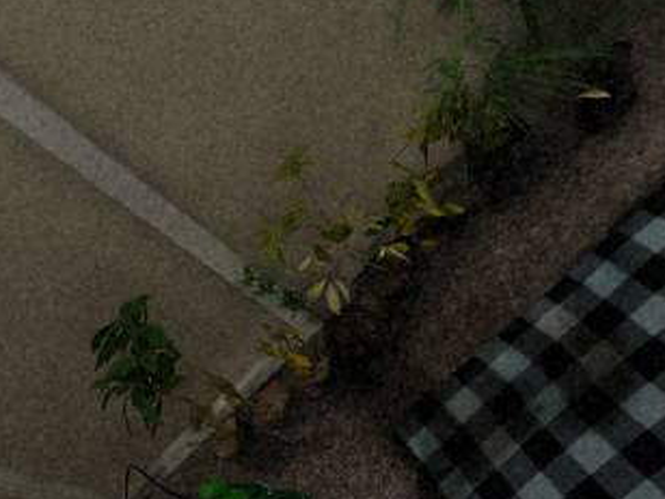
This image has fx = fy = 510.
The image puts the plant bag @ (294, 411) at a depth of 1.036m.
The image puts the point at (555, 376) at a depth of 0.849m.
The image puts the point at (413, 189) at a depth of 1.036m.
